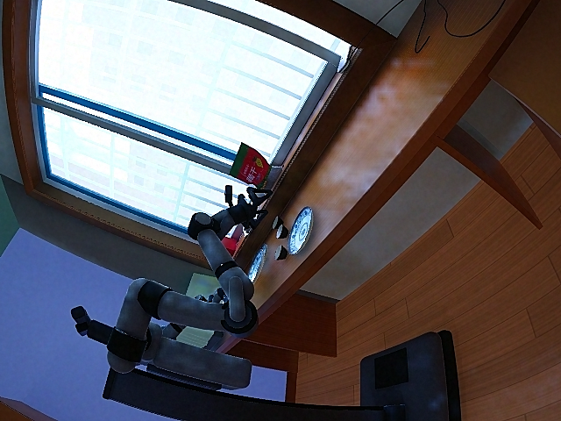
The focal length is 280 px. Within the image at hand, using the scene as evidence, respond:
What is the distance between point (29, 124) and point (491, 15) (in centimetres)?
204.4

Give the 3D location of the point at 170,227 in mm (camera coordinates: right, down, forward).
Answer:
(-710, 110, 1745)

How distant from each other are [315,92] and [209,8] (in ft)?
1.70

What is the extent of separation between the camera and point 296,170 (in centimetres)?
118.8

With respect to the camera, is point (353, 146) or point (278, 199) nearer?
point (353, 146)

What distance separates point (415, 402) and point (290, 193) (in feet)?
3.37

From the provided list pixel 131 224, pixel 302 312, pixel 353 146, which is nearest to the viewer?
pixel 353 146

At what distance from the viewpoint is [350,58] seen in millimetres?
834

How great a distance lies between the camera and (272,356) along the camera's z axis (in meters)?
2.12

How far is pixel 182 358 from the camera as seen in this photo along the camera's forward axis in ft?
2.24

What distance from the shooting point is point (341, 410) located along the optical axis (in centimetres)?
78.4

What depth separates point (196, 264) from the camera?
5.772 feet

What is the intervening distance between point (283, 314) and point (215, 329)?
126.5cm

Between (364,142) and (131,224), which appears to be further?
(131,224)

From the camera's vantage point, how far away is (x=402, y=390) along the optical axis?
89.7 cm

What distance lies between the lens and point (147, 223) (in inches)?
66.72

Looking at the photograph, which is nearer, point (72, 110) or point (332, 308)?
point (72, 110)

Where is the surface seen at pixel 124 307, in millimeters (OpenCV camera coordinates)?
(-386, 239, 603)

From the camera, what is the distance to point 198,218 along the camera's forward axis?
75.1cm

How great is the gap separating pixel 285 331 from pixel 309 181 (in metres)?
1.06

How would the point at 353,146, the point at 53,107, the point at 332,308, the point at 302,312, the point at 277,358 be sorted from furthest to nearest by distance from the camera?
the point at 277,358
the point at 332,308
the point at 302,312
the point at 53,107
the point at 353,146

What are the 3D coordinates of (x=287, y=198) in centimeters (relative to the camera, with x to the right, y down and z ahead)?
(3.4, -5.4, 130.3)

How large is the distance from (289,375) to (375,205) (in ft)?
6.27
